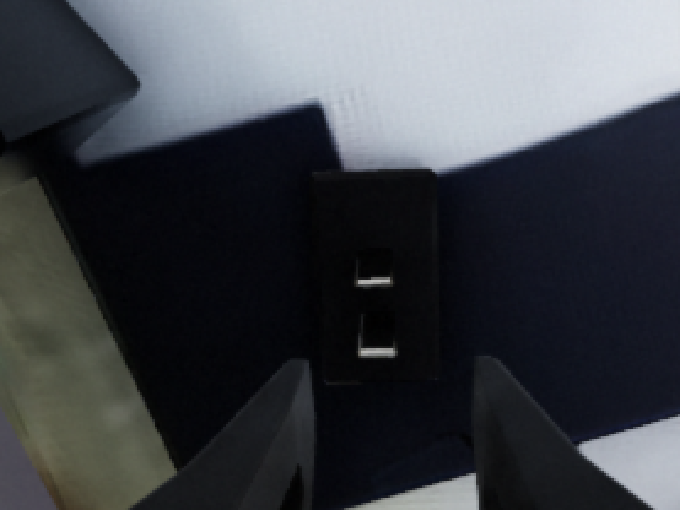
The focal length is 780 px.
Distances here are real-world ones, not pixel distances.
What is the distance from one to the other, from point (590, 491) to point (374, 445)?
97mm

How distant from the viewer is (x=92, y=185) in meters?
0.149

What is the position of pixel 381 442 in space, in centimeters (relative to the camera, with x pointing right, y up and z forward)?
(0.9, -3.9, 16.4)

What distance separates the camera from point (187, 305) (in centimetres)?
15.6

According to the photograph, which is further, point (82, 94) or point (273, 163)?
point (273, 163)

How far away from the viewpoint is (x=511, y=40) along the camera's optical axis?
135mm

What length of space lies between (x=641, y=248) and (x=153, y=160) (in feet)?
0.309

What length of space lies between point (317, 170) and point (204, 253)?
0.090ft

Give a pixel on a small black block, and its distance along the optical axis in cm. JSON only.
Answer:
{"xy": [386, 216], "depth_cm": 14.0}

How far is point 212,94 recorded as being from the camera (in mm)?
142

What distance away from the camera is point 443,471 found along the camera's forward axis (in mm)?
166

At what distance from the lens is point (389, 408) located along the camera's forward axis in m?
0.162

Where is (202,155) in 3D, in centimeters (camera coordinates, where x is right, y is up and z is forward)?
(-2.5, 1.9, 14.6)

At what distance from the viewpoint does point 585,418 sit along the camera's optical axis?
0.524 ft

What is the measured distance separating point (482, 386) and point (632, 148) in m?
0.065

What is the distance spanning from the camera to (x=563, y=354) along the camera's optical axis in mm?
155
